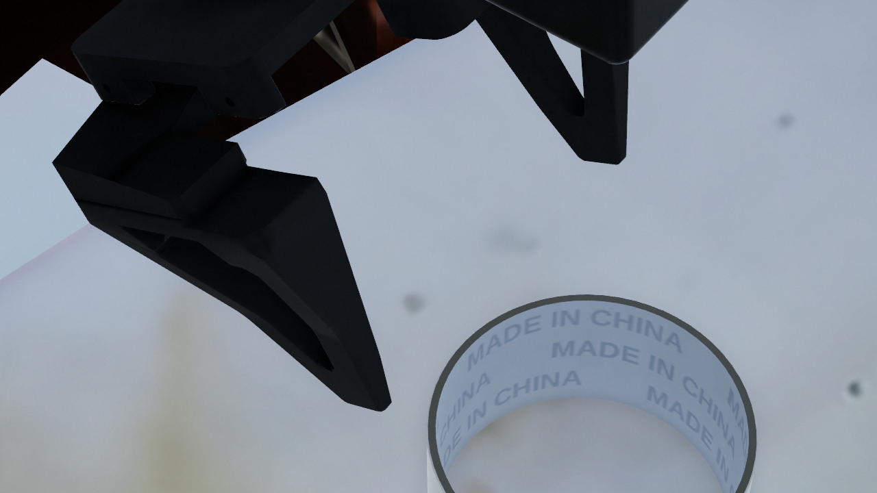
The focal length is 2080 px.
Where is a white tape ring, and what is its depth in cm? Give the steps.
Location: (546, 353)
Edges: (431, 393), (748, 393)
Span in pixels = 748 - 431 = 317 px
True span ≈ 7.8 cm
Depth = focal length · true span / span in pixels = 2080 · 7.8 / 317 = 51.2 cm
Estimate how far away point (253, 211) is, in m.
0.419
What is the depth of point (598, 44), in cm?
37.6
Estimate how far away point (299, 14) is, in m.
0.414
